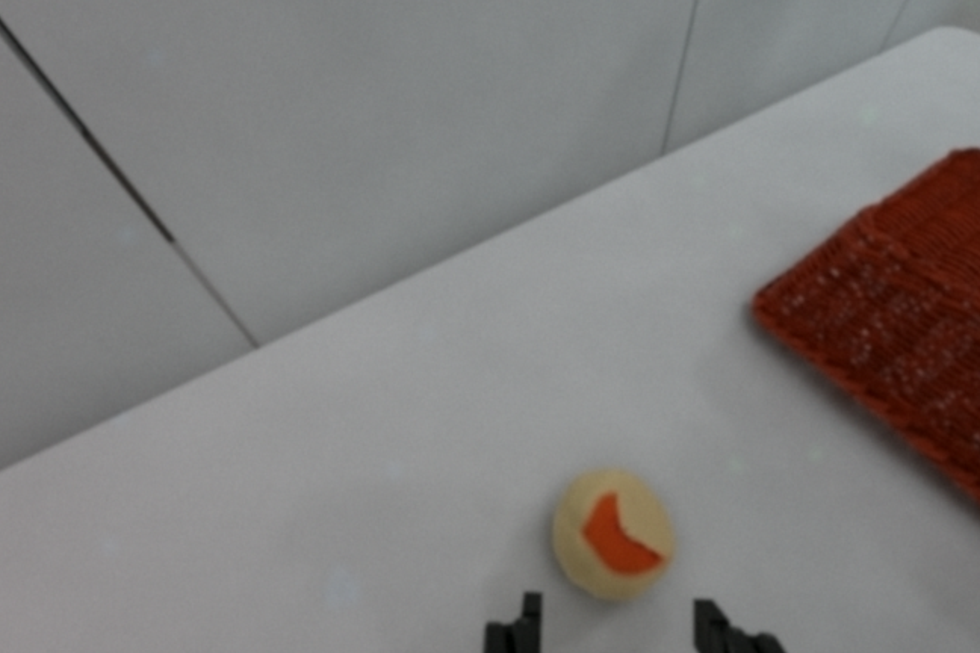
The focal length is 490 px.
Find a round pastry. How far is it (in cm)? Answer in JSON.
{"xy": [620, 514], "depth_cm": 22.1}
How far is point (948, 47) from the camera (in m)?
0.629
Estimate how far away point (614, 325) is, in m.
0.354
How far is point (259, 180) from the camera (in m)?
0.269
